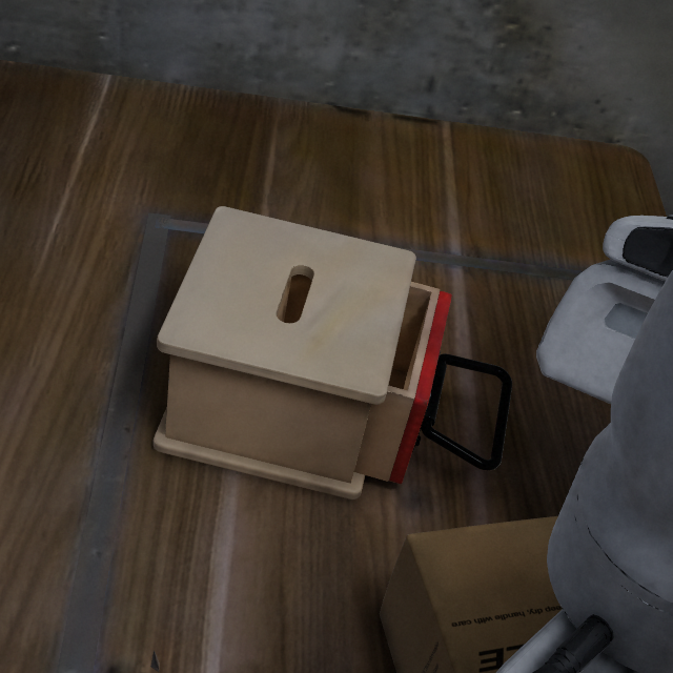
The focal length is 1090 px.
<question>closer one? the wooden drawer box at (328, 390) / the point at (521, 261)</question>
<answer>the wooden drawer box at (328, 390)</answer>
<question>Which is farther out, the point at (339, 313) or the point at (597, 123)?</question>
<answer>the point at (597, 123)</answer>
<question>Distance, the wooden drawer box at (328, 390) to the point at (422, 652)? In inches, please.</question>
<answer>6.6 inches</answer>
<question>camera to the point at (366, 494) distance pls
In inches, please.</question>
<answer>30.0 inches</answer>
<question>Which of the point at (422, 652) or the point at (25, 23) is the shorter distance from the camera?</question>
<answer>the point at (422, 652)</answer>
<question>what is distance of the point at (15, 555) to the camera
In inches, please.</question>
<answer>27.1 inches</answer>
